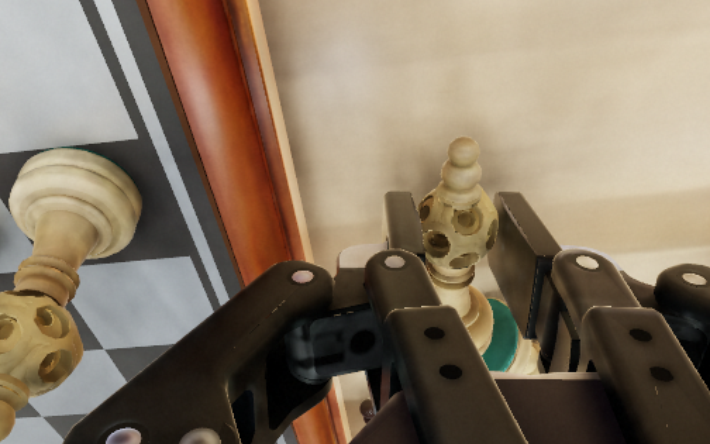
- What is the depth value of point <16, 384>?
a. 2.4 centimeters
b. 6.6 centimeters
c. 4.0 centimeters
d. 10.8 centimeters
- d
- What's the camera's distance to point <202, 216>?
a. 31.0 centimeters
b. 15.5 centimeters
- b
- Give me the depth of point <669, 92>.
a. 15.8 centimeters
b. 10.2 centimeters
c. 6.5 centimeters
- a
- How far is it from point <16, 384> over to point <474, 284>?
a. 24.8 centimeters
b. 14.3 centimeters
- b
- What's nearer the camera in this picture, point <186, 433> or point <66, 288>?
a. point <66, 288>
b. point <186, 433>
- b
